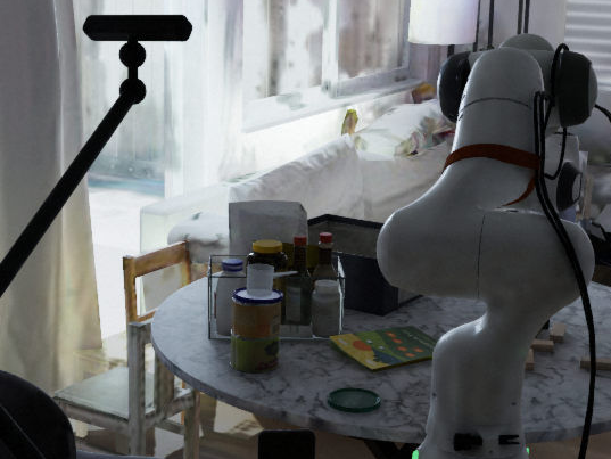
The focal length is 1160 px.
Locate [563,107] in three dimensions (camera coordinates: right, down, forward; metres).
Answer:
(0.346, -0.163, 1.549)

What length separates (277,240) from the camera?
7.196 ft

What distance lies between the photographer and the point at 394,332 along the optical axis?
7.066ft

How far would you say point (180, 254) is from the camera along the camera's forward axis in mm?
3383

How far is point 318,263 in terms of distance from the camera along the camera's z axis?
223.0 cm

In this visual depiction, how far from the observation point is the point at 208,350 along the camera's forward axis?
2082 millimetres

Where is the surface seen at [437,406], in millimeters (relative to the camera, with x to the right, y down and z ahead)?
(160, 213, 1406)

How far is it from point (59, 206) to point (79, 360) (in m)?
2.110

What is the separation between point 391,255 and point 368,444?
1.065 meters

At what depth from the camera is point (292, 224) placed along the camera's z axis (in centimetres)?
223.7

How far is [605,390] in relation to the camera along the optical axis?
6.391 ft

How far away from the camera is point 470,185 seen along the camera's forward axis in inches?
54.55

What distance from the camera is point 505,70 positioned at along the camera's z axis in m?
1.463

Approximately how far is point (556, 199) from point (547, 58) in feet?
1.355

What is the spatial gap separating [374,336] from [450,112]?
63.4 cm

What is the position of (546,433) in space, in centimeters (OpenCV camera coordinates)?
(36.8, 31.1, 178.0)
